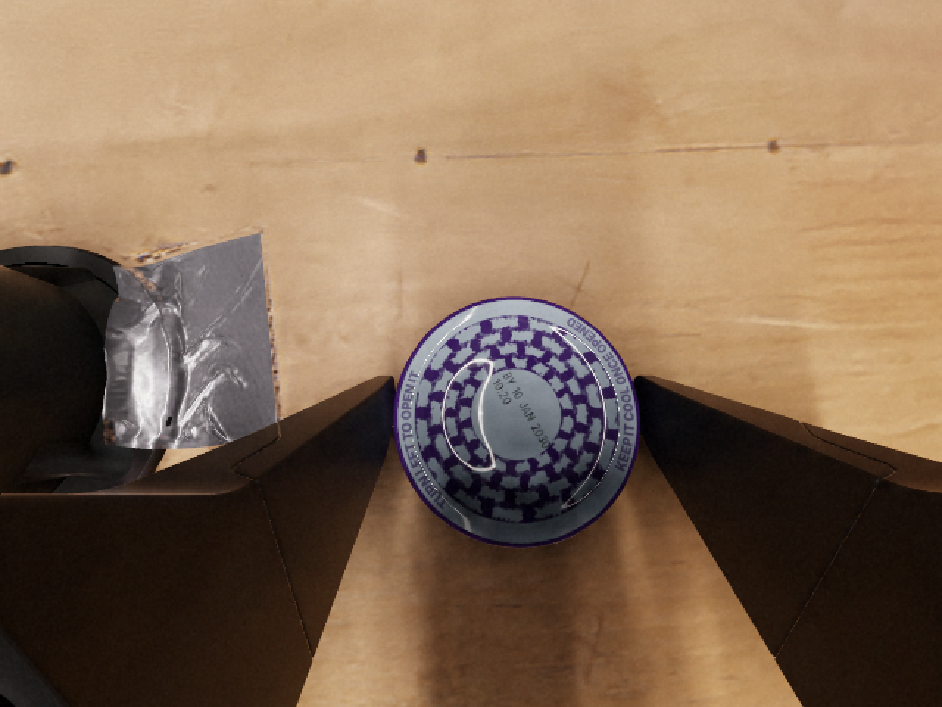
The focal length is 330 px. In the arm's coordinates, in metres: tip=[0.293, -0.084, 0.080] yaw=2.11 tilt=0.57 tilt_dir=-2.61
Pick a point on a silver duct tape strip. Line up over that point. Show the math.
Silver duct tape strip: at (175, 330)
Where the gripper would land: (500, 396)
Offset right in the picture ~ -0.107 m
Offset up in the picture ~ 0.022 m
Picture right, in the arm's axes = (cos(yaw), sin(yaw)) = (cos(2.11), sin(2.11)) = (-0.513, 0.858)
Picture up, in the arm's axes = (-sin(yaw), cos(yaw)) = (-0.858, -0.513)
Move = offset right * picture right + offset up * picture up = -0.107 * (-0.513, 0.858) + 0.022 * (-0.858, -0.513) = (0.036, -0.103) m
Goal = tip + move = (0.293, -0.084) + (0.036, -0.103) = (0.329, -0.187) m
Distance to move = sqrt(0.036**2 + (-0.103)**2) = 0.109 m
Already lined up (within 0.02 m)? 0.109 >= 0.02, so no
